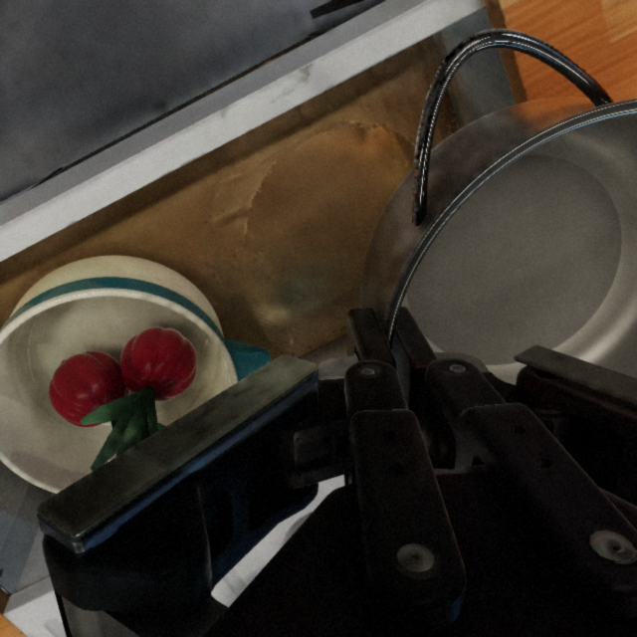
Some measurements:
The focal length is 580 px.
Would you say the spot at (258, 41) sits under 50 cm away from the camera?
no

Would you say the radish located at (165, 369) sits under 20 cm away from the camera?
no

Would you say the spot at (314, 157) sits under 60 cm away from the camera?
yes

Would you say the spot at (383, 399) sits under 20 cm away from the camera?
yes

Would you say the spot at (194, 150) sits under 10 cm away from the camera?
no

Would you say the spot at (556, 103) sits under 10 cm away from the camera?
no

